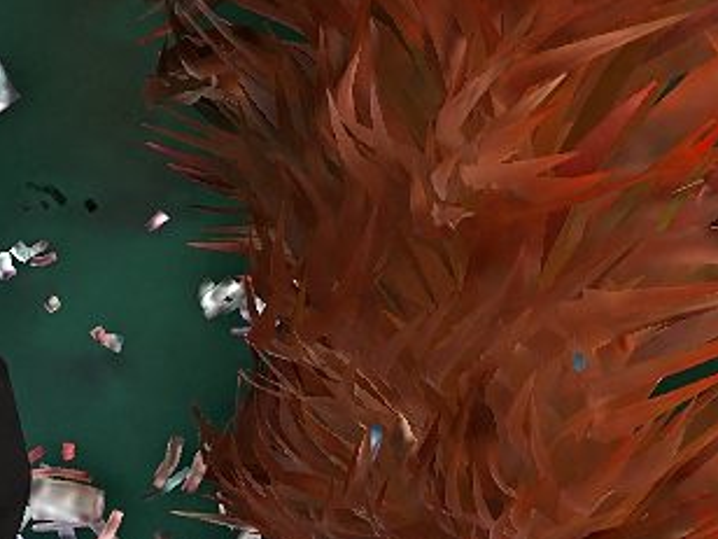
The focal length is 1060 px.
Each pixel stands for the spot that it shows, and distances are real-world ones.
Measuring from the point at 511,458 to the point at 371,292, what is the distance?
4.1cm

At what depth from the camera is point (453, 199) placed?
0.178 m

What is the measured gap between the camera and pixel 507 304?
172 mm

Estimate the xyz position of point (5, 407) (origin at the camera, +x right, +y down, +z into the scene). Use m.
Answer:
(-0.030, 0.012, 0.093)

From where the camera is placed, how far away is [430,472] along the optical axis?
18.3 cm

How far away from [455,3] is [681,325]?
6.9 centimetres

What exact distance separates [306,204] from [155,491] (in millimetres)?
84

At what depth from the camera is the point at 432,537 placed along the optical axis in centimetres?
19.2

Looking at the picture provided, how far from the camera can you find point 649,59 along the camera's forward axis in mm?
189

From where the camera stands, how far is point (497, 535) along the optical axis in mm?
163

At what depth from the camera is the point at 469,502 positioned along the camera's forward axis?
18.9 cm

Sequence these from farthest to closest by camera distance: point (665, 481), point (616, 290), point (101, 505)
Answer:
1. point (101, 505)
2. point (665, 481)
3. point (616, 290)

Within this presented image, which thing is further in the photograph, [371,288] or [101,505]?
[101,505]

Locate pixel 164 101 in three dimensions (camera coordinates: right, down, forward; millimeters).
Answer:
(-36, -31, 202)

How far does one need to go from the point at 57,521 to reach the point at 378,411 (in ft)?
0.287

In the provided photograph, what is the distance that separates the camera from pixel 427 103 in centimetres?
19.8

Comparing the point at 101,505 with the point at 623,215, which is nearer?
the point at 623,215
